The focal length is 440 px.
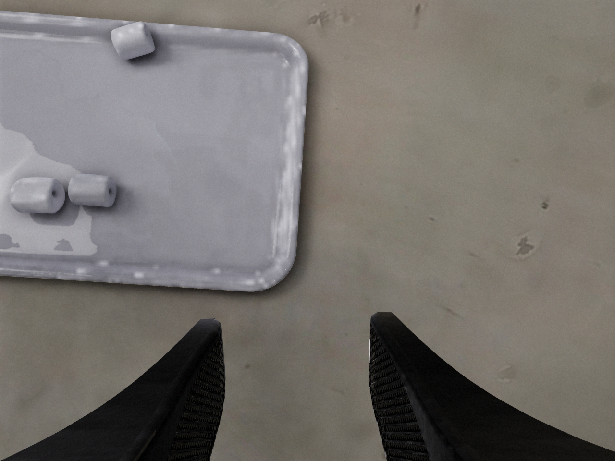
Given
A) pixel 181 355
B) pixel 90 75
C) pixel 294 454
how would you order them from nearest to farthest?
pixel 181 355, pixel 294 454, pixel 90 75

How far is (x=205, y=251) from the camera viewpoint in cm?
28.1

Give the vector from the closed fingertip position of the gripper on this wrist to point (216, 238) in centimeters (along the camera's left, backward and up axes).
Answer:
(5.6, -16.4, 2.5)

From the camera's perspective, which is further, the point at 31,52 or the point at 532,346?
the point at 31,52

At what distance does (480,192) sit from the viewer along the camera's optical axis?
1.010 ft

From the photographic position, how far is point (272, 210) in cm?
29.2

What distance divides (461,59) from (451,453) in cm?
33.9

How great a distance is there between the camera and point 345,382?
0.27 m

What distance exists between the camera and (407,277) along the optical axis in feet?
0.94

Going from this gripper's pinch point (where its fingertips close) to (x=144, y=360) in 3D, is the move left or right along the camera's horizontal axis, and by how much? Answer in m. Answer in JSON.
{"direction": "left", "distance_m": 0.094}

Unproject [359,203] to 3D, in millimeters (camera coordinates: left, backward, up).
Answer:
(-35, -301, 18)

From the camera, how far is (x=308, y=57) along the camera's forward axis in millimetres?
335

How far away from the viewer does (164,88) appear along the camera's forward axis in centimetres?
31.6

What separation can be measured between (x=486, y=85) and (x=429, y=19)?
71mm

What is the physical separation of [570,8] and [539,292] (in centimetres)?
24.3

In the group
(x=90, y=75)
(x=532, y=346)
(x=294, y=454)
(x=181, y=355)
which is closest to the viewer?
(x=181, y=355)

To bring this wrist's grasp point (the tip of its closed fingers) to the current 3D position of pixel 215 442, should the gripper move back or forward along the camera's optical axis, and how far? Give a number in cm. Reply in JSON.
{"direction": "forward", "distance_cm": 13.2}

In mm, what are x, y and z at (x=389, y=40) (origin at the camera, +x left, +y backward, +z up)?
(-64, -344, 147)

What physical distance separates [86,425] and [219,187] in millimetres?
235

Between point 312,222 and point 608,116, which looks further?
point 608,116

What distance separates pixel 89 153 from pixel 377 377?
26.6 centimetres

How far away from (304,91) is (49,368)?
23.8cm

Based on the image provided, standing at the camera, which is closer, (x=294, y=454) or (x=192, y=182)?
(x=294, y=454)

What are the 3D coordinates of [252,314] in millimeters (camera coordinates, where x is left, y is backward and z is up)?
(34, -275, -52)

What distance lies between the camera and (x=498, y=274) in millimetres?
290

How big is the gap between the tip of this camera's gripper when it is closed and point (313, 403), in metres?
0.16

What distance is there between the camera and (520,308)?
0.28 metres
